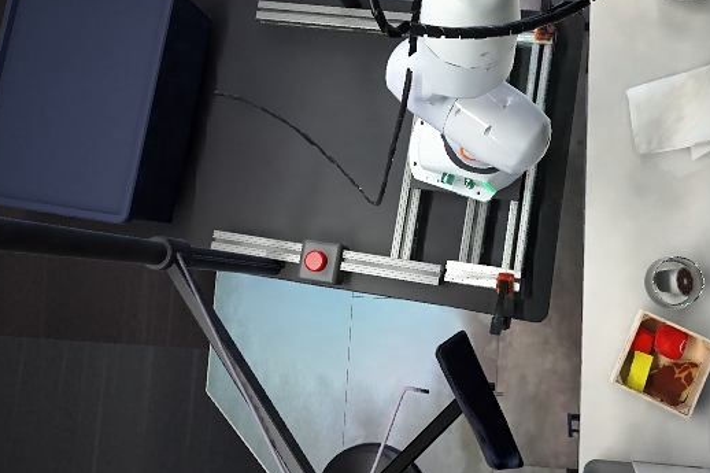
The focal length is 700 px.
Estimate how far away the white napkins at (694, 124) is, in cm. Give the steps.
Real size ≈ 14.7 cm
Opposite edges: (680, 74), (703, 153)
Size in the image = sqrt((703 - 680)^2 + (153 - 74)^2) = 82 px
Distance = focal length * real size / size in the image = 700 * 14.7 / 82 = 125.5 cm
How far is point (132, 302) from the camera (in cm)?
233.2
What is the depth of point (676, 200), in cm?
124.4
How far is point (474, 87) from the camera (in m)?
0.828
